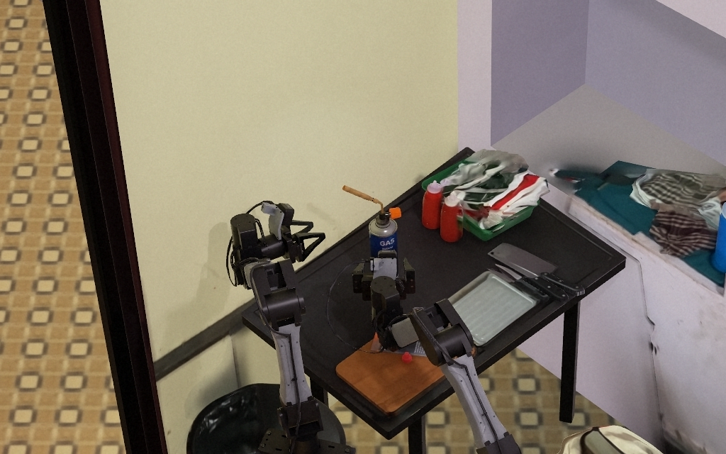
Taking depth into account, what's the distance between the red squeeze bottle at (452, 216) and the crumpled packets at (468, 180)? No need to be exact. Write numbers in words.
fourteen centimetres

I need the actual distance from the rectangular tray at (500, 304) to the steel cleaver at (535, 266), not the on-screen one. No need to be exact. Write numbers in words.
sixteen centimetres

What's the z-distance of the crumpled packets at (468, 180) from the camera? No need to be exact. Write numbers in words.
four hundred eighty-two centimetres

